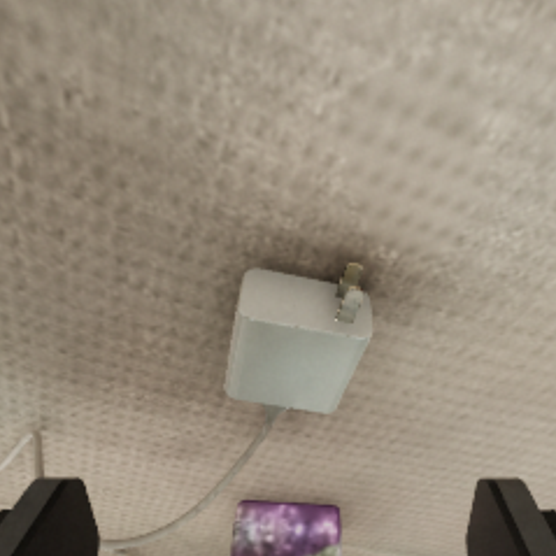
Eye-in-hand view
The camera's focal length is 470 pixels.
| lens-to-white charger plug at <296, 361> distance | 17.5 cm. |
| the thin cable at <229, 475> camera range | 23.0 cm. |
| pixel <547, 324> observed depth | 18.8 cm. |
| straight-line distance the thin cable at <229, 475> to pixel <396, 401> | 9.3 cm. |
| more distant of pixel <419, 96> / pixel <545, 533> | Pixel <419, 96>. |
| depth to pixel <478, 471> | 27.4 cm. |
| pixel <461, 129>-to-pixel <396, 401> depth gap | 9.2 cm. |
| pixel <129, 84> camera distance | 14.4 cm. |
